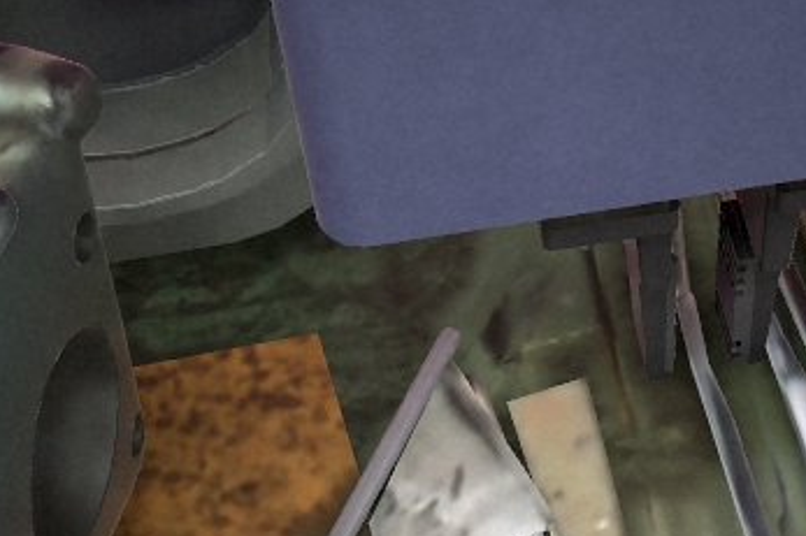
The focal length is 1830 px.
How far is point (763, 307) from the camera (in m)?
0.39
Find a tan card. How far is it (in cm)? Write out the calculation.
Location: (572, 437)
Opposite edges: (543, 496), (612, 475)
Size in the image = √((612 − 543)² + (496 − 475)²) = 72 px
Actual size ≈ 1.5 cm
Distance = focal length × actual size / size in the image = 1830 × 1.5 / 72 = 38.1 cm
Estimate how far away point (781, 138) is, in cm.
32.1
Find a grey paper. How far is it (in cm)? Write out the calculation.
Location: (444, 495)
Opposite edges: (369, 527), (503, 440)
Size in the image = √((503 − 369)² + (527 − 440)²) = 160 px
Actual size ≈ 3.3 cm
Distance = focal length × actual size / size in the image = 1830 × 3.3 / 160 = 37.7 cm
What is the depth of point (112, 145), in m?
0.41
